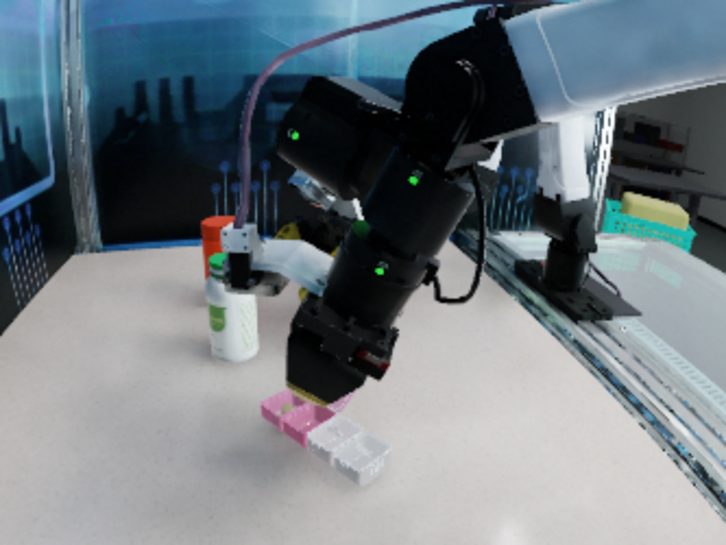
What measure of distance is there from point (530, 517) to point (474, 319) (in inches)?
12.59

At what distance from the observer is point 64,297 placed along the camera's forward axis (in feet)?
1.984

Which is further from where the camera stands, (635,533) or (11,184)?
(11,184)

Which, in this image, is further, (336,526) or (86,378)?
(86,378)

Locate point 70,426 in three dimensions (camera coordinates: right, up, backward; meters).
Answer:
(-0.260, -0.132, -0.361)

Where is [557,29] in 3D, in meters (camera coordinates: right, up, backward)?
(0.093, 0.118, -0.201)

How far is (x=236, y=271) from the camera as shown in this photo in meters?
0.307

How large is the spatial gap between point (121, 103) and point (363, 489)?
2.506ft

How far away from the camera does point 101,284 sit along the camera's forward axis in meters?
0.651

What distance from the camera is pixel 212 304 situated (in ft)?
1.498

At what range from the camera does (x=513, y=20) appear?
0.211 metres

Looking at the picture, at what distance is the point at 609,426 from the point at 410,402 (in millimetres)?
196

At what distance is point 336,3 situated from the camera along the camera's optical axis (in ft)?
2.544

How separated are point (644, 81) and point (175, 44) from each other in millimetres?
778

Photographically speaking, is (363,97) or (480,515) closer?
(363,97)

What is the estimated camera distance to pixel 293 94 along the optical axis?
823mm

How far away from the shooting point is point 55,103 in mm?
682
